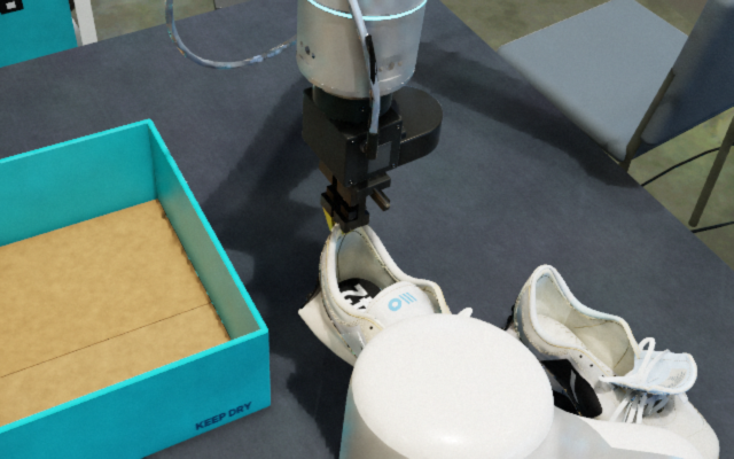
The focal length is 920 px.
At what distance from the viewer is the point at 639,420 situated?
0.98 m

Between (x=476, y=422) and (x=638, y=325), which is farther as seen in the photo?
(x=638, y=325)

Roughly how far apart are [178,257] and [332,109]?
50.4 cm

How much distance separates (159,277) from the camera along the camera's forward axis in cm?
116.7

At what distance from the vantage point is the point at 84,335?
1099 millimetres

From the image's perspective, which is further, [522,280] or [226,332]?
[522,280]

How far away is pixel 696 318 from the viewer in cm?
118.3

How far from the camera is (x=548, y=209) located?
1303 mm

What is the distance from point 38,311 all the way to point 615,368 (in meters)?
0.69

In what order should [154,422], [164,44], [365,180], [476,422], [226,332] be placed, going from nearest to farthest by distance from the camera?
[476,422] → [365,180] → [154,422] → [226,332] → [164,44]

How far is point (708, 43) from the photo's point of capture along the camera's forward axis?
5.604 ft

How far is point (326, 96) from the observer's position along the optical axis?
29.59 inches

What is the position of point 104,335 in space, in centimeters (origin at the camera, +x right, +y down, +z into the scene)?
(-31.3, 12.7, 110.1)

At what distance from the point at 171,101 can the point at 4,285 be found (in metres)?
0.41

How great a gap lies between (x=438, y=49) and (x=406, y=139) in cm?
78.4

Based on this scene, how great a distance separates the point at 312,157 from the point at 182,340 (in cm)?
36.8

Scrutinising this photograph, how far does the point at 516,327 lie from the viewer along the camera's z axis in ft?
3.58

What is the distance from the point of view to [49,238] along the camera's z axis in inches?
47.26

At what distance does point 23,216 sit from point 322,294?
0.48m

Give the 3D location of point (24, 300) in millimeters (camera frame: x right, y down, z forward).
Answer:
(-419, 86, 1130)

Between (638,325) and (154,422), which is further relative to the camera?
(638,325)

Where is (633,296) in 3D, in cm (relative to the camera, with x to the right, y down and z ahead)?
(34.7, 8.7, 120.2)

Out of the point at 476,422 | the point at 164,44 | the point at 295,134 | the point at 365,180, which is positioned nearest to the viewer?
the point at 476,422
